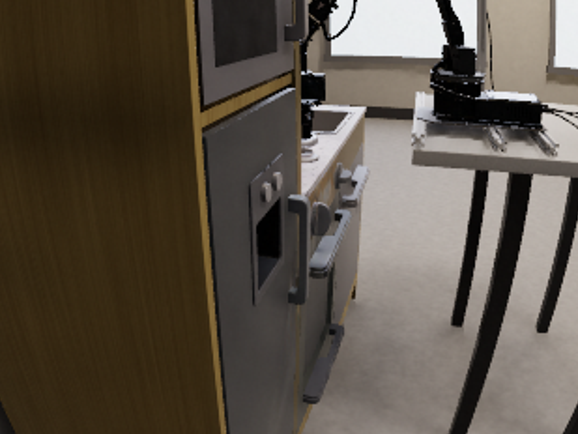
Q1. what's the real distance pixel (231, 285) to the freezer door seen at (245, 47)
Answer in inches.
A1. I'd say 8.5 inches.

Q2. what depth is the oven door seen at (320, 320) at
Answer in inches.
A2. The oven door seen at (320, 320) sits about 39.3 inches away.

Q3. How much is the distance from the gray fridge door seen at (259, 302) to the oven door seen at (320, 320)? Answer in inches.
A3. Estimated: 19.8 inches.

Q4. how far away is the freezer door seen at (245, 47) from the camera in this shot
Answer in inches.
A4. It's roughly 15.8 inches from the lens.

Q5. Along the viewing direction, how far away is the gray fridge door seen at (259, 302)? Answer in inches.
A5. The gray fridge door seen at (259, 302) sits about 20.5 inches away.

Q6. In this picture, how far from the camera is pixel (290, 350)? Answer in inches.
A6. Somewhere near 27.7 inches.

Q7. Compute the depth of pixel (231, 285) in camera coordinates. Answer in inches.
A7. Around 17.0 inches.

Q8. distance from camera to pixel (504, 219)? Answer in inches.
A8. That's 28.6 inches.

